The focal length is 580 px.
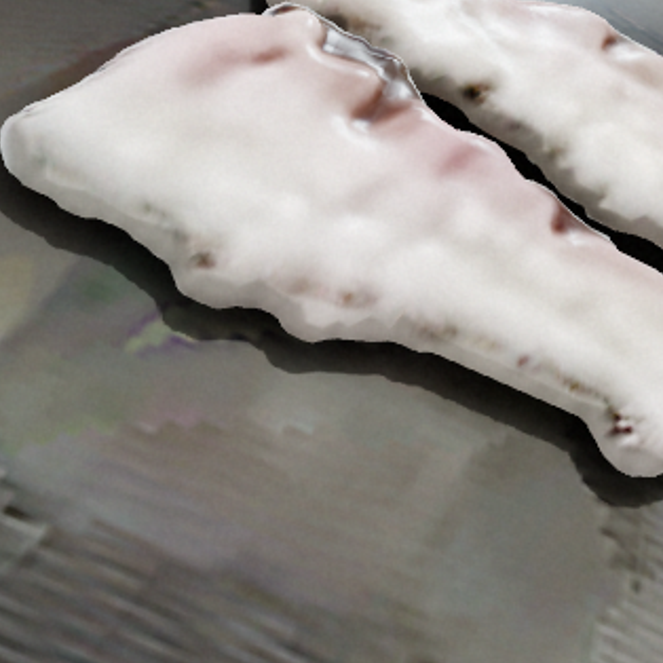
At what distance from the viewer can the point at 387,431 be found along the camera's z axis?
0.330ft

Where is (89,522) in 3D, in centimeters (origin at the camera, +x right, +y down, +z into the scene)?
(-3.3, 2.5, 9.0)

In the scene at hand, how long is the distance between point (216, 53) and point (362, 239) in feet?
0.148

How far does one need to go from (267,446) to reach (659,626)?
0.070m

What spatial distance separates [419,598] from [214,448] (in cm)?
3.8

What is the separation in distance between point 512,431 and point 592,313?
26 millimetres

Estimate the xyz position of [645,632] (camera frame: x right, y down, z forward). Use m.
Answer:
(0.050, 0.046, 0.102)

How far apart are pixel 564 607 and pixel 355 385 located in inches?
1.85

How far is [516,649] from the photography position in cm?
9.7

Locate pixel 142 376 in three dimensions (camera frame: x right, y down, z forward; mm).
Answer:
(-29, 6, 95)

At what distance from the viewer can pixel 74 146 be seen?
93mm

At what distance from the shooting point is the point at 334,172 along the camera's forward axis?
100 millimetres

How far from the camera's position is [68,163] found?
9.3 cm

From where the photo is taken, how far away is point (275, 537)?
0.094 m

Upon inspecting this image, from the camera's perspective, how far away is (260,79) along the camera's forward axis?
0.331 feet

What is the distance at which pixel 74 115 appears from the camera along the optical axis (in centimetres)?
9.3

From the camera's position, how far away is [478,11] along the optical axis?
0.387ft
